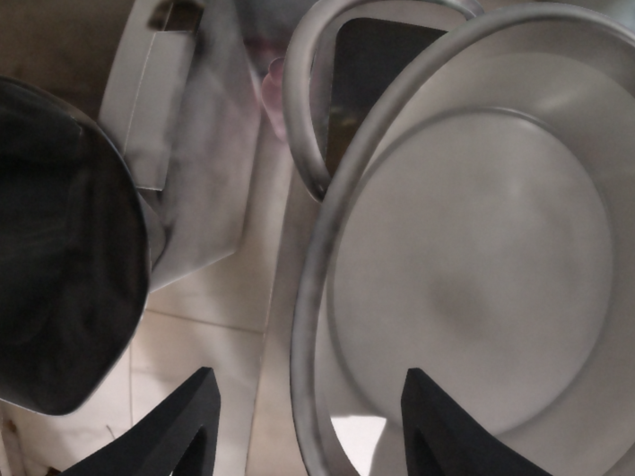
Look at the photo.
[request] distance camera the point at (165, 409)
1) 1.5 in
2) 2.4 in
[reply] 2) 2.4 in
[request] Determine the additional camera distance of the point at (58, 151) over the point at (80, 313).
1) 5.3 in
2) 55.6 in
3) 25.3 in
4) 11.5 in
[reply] 4) 11.5 in
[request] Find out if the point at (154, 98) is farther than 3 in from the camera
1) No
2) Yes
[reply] 2) Yes
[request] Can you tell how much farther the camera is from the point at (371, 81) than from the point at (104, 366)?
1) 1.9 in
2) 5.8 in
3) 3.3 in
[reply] 3) 3.3 in
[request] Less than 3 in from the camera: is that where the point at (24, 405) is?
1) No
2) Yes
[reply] 1) No
